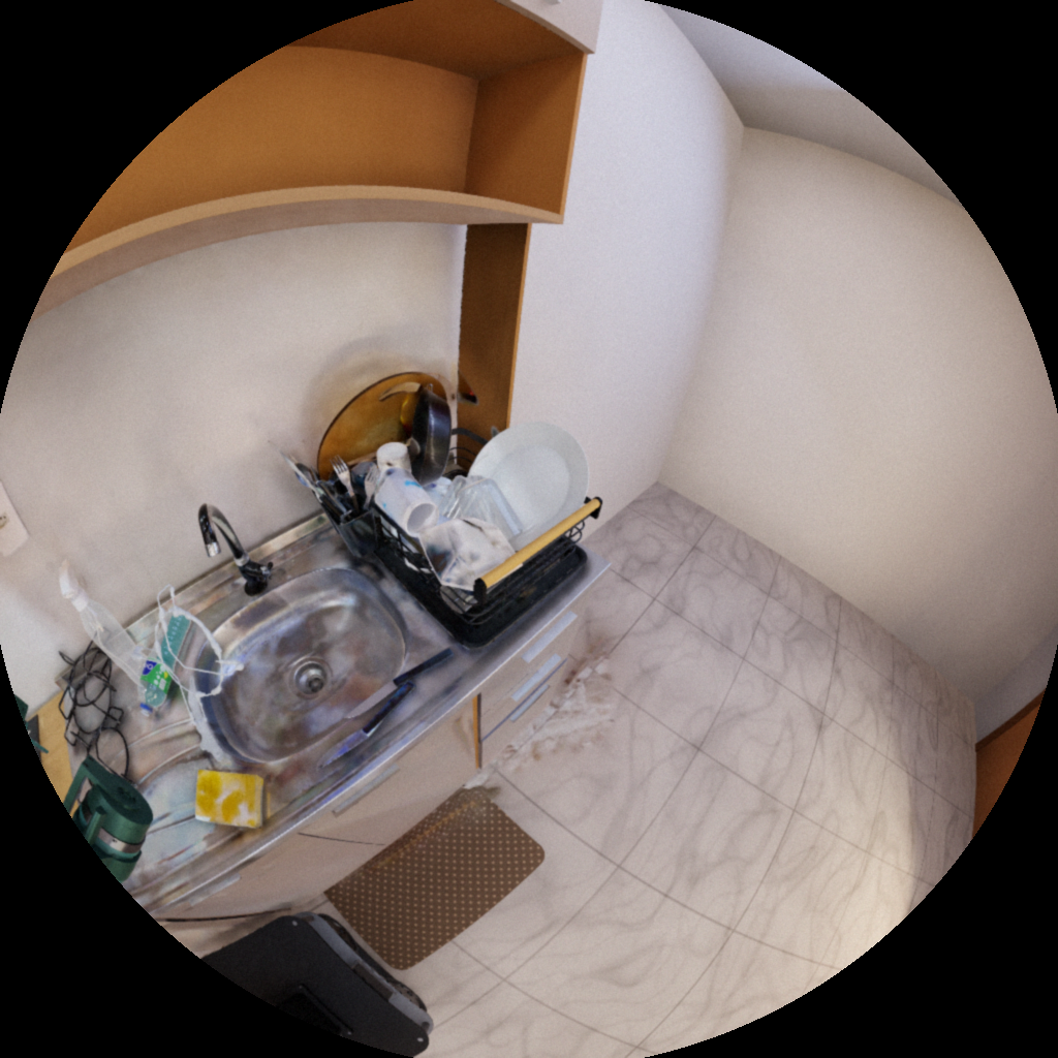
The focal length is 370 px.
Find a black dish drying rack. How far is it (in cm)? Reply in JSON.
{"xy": [351, 531], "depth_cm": 58.1}
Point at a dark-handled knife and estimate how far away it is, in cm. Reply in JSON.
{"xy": [373, 722], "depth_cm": 44.7}
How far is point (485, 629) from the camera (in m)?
0.596
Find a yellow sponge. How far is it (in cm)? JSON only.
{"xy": [221, 798], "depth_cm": 28.7}
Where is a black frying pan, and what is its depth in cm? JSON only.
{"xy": [438, 421], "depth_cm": 57.9}
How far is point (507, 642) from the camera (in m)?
0.587
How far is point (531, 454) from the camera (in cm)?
74.0
